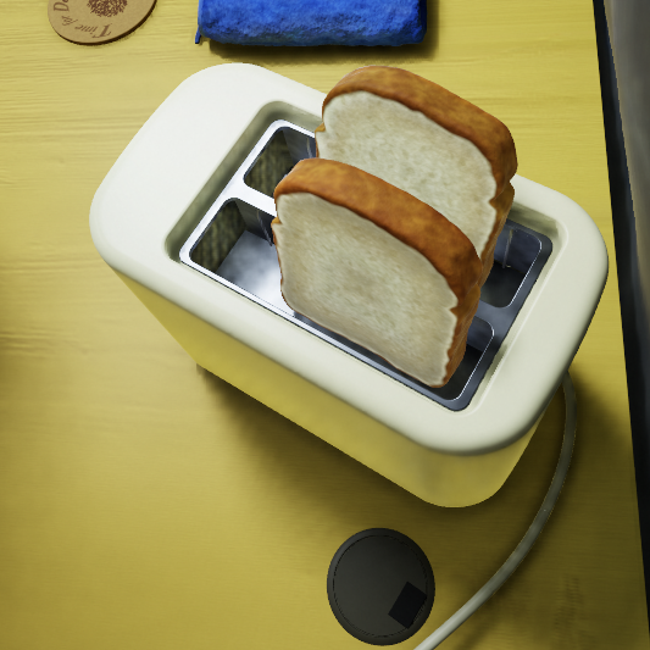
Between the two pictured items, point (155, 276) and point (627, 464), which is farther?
point (627, 464)

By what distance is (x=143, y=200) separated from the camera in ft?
1.08

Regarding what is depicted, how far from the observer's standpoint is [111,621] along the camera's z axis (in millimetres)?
427

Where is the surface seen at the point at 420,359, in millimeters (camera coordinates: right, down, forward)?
(40, 14, 315)

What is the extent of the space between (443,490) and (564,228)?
140mm

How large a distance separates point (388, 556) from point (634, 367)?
0.22 meters

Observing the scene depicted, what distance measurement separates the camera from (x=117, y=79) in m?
0.56

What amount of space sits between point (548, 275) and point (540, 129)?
24.3cm

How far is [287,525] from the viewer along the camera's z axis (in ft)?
1.42

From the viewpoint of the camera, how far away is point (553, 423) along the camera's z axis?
0.43 m

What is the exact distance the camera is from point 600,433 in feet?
1.40

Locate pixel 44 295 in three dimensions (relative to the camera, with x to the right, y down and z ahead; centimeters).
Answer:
(-19.4, -2.0, 50.5)

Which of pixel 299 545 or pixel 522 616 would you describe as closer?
pixel 522 616

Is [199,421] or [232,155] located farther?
[199,421]

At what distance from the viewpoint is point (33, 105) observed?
56.5cm

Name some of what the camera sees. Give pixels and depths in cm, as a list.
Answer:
- bread slice [392, 248]: 26.1 cm
- round coaster [112, 6]: 58.4 cm

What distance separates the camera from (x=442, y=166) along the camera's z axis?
0.29 meters

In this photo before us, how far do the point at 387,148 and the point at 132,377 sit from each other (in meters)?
0.26
